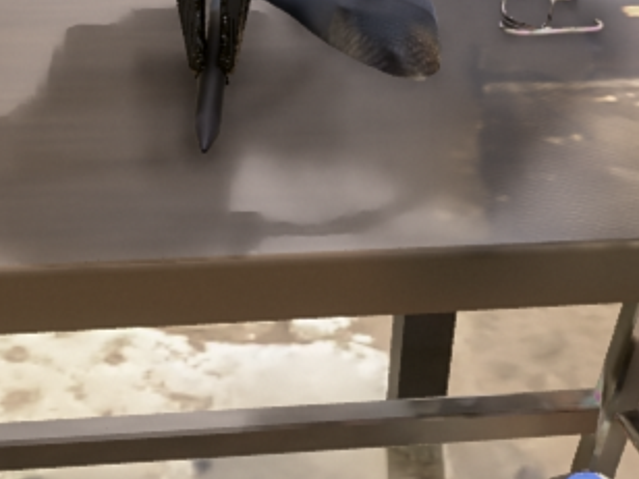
### Not the pixel distance, the real one: how far is the spot at pixel column 424, row 336 from the spot at pixel column 391, row 73, in m?
0.528 meters

### camera to the spot at pixel column 198, row 71 distance pls
In m, please.
0.437 meters

### Find the depth of the spot at pixel column 391, row 73. In m, please.
0.459 meters

### Range to the spot at pixel column 424, row 336, in m?
0.966 meters

### What distance separates the spot at pixel column 216, row 102 from the camera, in m?
0.421 meters

### What is the depth value of the spot at pixel column 403, row 30, in m?
0.465 meters

### Judging from the image, how far is the spot at pixel column 216, row 102 from the spot at pixel column 210, row 137, in m?
0.020 meters

